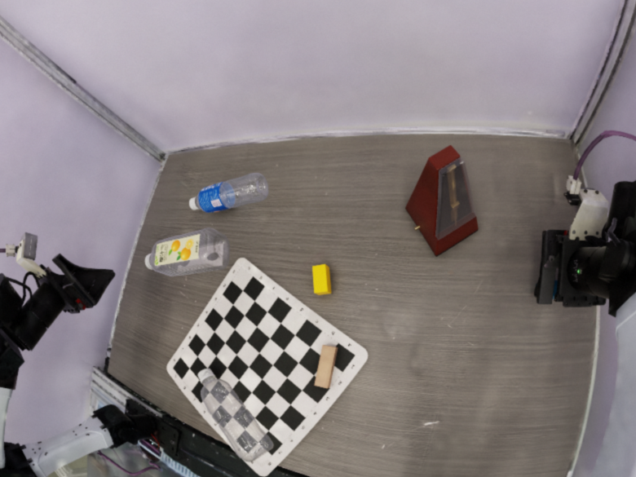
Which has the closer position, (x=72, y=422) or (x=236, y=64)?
(x=236, y=64)

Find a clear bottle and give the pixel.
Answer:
[240,196]

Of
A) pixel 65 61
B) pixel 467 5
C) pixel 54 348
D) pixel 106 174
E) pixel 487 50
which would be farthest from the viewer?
pixel 106 174

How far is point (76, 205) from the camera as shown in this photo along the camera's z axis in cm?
65.0

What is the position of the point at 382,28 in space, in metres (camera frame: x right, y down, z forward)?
(0.110, -0.334, 0.398)

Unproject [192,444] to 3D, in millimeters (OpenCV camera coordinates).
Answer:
(-267, 461, 520)

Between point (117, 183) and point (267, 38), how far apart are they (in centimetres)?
65.4

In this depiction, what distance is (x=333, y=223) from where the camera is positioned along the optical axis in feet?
1.930

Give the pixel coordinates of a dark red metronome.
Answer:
[426, 183]

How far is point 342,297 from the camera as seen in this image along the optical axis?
1.755 ft

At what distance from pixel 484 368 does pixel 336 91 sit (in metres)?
0.582

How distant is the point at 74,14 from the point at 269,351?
0.802 m

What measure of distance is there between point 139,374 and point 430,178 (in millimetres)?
780

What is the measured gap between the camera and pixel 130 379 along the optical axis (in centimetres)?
62.9

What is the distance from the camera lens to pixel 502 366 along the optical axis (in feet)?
1.322

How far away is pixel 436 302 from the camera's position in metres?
0.477

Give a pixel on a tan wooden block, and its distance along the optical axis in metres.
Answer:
[320,380], 0.481 metres

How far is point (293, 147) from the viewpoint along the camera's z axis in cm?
68.5

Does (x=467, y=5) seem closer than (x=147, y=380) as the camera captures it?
Yes

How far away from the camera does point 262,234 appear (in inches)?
24.97
